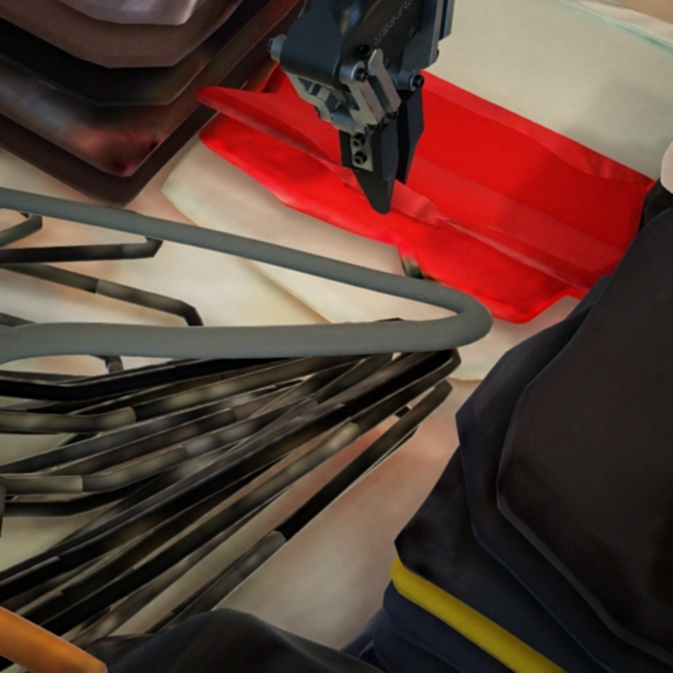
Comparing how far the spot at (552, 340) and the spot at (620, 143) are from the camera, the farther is the spot at (620, 143).
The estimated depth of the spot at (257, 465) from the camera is 83 cm.
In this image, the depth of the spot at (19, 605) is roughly 80 cm.
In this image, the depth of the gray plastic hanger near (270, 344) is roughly 86 cm.
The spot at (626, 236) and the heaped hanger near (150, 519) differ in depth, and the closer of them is the heaped hanger near (150, 519).
